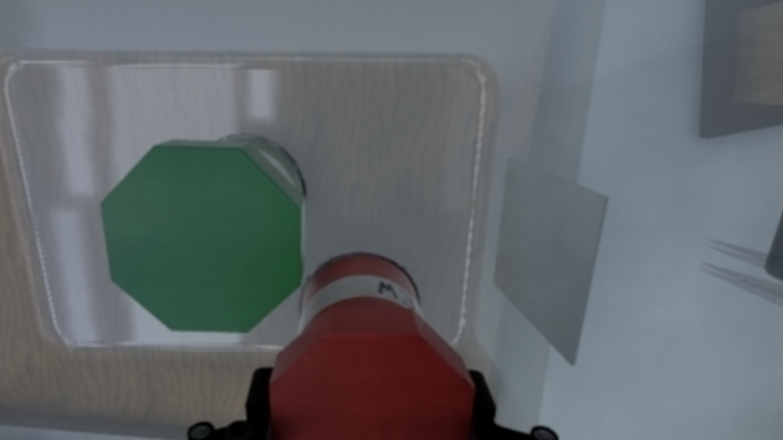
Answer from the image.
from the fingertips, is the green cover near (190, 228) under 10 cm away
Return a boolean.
True
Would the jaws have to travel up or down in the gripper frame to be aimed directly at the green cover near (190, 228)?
Up
